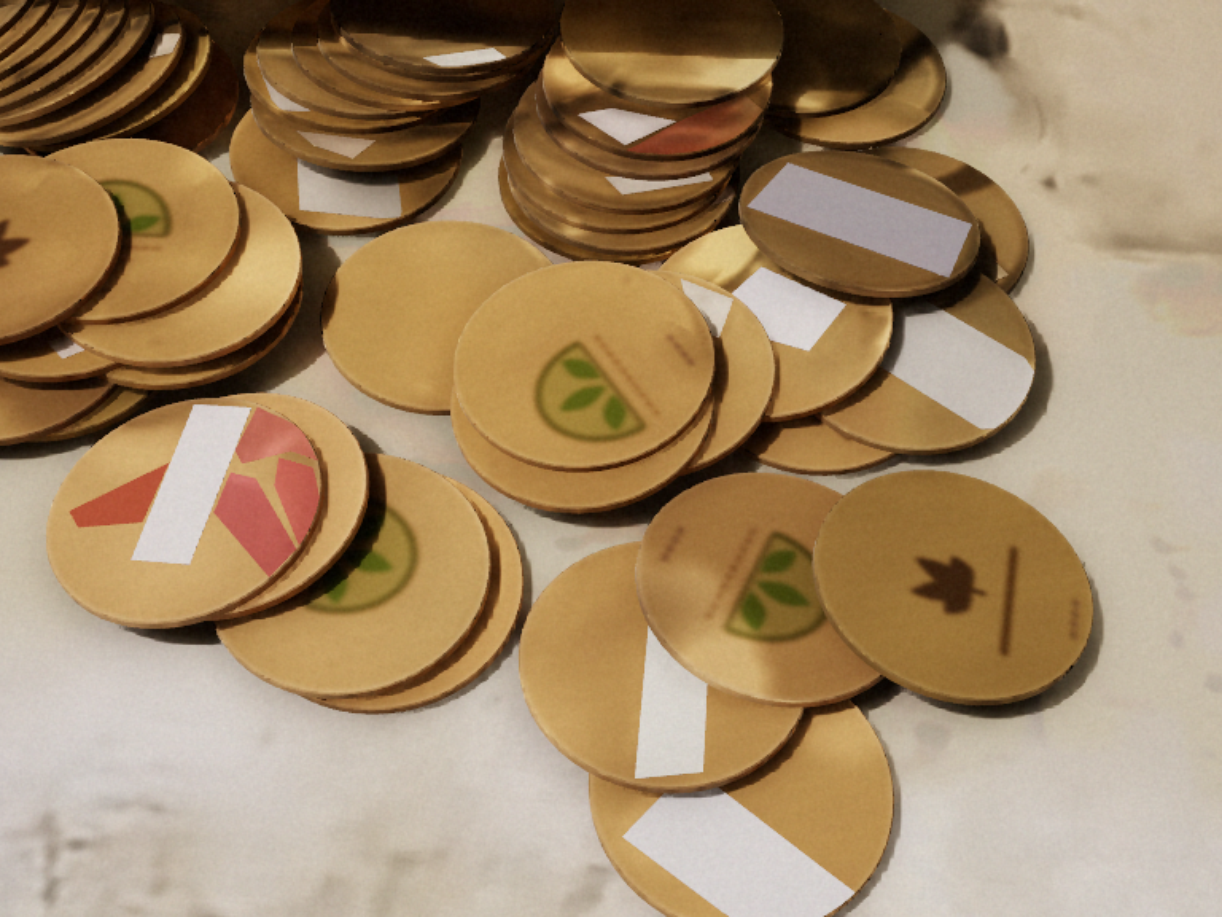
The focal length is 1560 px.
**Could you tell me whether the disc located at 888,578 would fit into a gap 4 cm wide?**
No

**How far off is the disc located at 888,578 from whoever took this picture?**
30.7 cm

